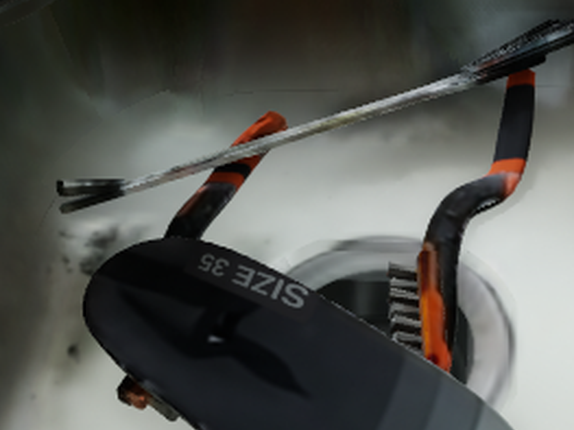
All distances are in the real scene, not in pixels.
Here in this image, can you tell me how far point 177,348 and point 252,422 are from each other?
0.044m

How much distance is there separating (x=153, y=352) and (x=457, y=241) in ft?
0.428

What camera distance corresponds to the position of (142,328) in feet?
1.469

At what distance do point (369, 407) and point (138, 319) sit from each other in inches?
3.77

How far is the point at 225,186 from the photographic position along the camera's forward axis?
0.511 metres

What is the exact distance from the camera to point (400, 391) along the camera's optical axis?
0.424m

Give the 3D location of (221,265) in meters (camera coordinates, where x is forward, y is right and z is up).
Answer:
(0.463, -0.025, -0.020)

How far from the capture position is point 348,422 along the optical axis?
1.366ft

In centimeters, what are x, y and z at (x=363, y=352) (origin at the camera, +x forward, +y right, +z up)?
(43.4, 2.9, -5.2)

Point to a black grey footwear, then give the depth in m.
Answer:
[206,337], 0.444 m

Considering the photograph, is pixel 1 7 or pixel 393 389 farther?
pixel 393 389

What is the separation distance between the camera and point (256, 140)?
513 millimetres

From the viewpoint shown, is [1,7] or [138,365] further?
[138,365]

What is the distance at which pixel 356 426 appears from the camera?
1.362 ft

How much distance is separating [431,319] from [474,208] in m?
0.065

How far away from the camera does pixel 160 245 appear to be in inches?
18.53

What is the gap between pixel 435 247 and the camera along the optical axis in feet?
1.544

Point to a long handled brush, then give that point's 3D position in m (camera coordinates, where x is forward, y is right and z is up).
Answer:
(531, 51), at (0.486, 0.104, 0.070)

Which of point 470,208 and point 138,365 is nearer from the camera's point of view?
point 138,365
